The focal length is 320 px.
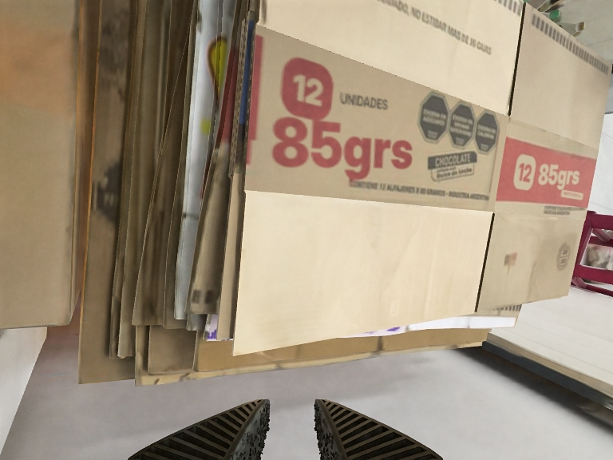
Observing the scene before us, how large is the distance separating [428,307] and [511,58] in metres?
0.224

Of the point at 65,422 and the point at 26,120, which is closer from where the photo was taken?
the point at 26,120

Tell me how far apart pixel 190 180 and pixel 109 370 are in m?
0.239

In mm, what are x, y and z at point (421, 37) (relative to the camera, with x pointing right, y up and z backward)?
(79, 132, -224)

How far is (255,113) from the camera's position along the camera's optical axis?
173 millimetres

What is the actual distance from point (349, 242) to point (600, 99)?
14.94 inches

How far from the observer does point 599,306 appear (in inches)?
45.80

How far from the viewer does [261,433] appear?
112 mm

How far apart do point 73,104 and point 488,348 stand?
2.771ft

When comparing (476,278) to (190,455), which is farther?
(476,278)

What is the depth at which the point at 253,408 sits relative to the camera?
111 mm

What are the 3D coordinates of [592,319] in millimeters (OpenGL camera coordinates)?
(845, -265, -960)

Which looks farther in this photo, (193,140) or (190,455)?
(193,140)

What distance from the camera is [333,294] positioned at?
21.9cm

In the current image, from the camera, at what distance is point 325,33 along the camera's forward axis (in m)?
0.186

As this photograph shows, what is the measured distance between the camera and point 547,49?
1.000ft

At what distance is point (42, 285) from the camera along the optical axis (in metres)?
0.265
